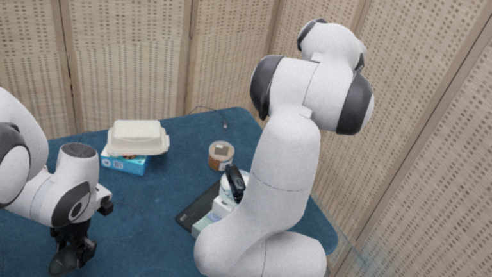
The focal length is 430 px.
The camera sees the beige lidded food container at (122, 134) at a depth of 1.3 metres.
The 3D distance between the jar at (216, 166) and the black stapler at (239, 188) comes to 0.3 metres.
A ruler laid along the beige lidded food container at (122, 134) would read about 0.2 metres.
